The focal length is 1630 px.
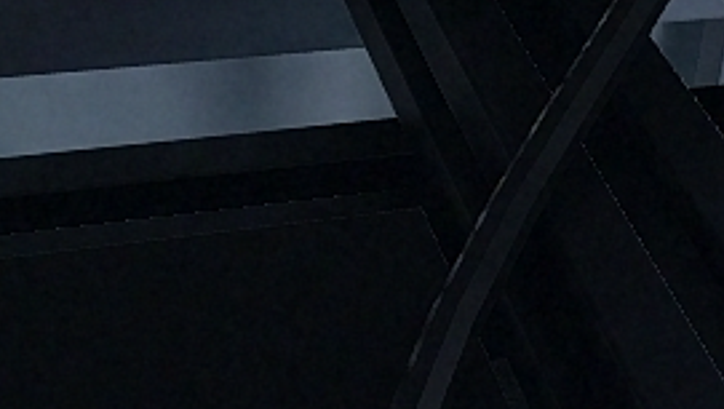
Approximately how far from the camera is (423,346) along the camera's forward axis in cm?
18.5

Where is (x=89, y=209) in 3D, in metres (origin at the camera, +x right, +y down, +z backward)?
(-0.041, 0.001, -0.254)

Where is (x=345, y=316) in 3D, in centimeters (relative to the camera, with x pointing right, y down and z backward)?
(-0.2, 1.5, -21.6)

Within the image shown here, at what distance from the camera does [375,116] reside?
1223 millimetres

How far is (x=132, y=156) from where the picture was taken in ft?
0.847

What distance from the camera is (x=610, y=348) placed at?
18.1cm

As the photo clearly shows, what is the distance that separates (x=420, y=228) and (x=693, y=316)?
52mm

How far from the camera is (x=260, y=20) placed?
38.2 cm

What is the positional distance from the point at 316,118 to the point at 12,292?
0.997 m

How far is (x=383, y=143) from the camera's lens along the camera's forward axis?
0.864 ft

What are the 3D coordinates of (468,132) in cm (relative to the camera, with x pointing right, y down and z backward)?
(1.5, -1.0, -22.7)

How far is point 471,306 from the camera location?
0.617 feet

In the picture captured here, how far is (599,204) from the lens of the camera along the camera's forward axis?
0.201m

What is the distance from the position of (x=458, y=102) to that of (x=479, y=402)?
0.047 metres

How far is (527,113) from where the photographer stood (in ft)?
0.712

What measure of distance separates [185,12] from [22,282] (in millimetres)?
165

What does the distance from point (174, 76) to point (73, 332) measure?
96.2cm
